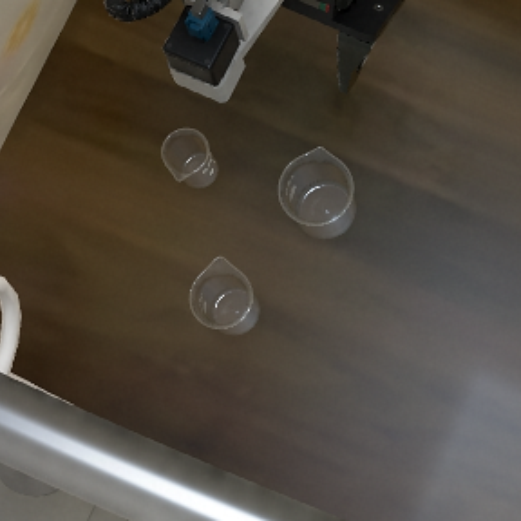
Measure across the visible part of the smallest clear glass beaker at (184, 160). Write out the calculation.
Real size ≈ 3.7 cm
Endpoints: (168, 169), (209, 148)
Apparent size = √((209 − 168)² + (169 − 148)²) = 46 px
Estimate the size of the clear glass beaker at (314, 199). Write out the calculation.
Real size ≈ 5.9 cm
Endpoints: (294, 220), (347, 167)
Apparent size = √((347 − 294)² + (220 − 167)²) = 75 px
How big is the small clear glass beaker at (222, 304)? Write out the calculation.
Real size ≈ 4.8 cm
Endpoints: (204, 325), (246, 278)
Apparent size = √((246 − 204)² + (325 − 278)²) = 63 px
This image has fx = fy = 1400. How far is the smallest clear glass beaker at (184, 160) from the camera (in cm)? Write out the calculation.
Depth = focal length × real size ÷ apparent size = 1400 × 3.7 ÷ 46 = 112.6 cm
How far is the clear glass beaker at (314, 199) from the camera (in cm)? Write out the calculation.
Depth = focal length × real size ÷ apparent size = 1400 × 5.9 ÷ 75 = 110.1 cm
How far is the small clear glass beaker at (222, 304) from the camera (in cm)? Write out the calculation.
Depth = focal length × real size ÷ apparent size = 1400 × 4.8 ÷ 63 = 106.7 cm
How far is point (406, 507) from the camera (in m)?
1.111
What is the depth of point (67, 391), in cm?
114.2
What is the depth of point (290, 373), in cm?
113.7
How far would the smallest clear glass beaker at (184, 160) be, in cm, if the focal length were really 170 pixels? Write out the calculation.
Depth = focal length × real size ÷ apparent size = 170 × 3.7 ÷ 46 = 13.7 cm
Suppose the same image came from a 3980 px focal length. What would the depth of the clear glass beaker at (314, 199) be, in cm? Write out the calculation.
Depth = focal length × real size ÷ apparent size = 3980 × 5.9 ÷ 75 = 313.1 cm
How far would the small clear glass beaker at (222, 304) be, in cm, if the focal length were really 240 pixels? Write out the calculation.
Depth = focal length × real size ÷ apparent size = 240 × 4.8 ÷ 63 = 18.3 cm
